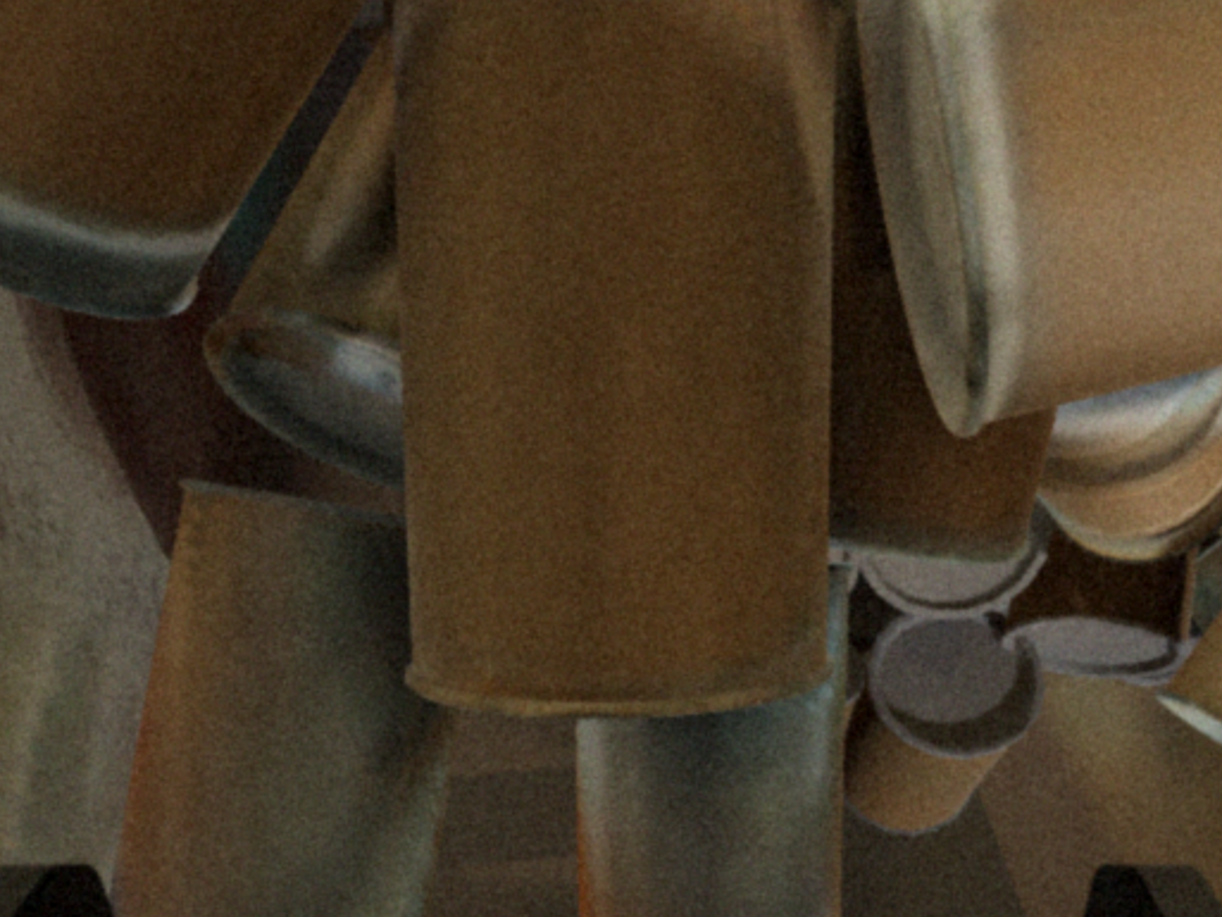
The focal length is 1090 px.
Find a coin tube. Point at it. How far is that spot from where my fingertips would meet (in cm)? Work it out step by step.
Where the fingertips would meet: at (602, 891), depth ≈ 10.2 cm
Coin tube: at (572, 63), depth ≈ 13.1 cm
Ahead = object depth - fingertip depth = 13.1 - 10.2 = 2.9 cm
Right of the fingertips ≈ -0.5 cm
Down from the fingertips ≈ -9.2 cm
Total distance = √(ahead² + right² + down²) = √(2.9² + (-0.5)² + (-9.2)²) = 9.7 cm
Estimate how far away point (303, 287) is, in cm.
19.0
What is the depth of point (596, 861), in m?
0.250
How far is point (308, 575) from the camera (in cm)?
20.0
